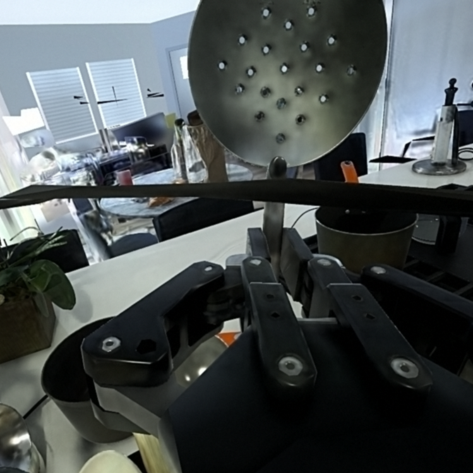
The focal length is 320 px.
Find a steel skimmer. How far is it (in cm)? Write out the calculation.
Position in the image: (328, 19)
Edge pixels: (190, 89), (377, 89)
Apparent size = 377 - 190 = 187 px
Actual size ~ 8.1 cm
Depth = focal length * actual size / apparent size = 320 * 8.1 / 187 = 13.9 cm
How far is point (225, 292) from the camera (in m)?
0.120
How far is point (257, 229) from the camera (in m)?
0.162
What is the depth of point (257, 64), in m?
0.136
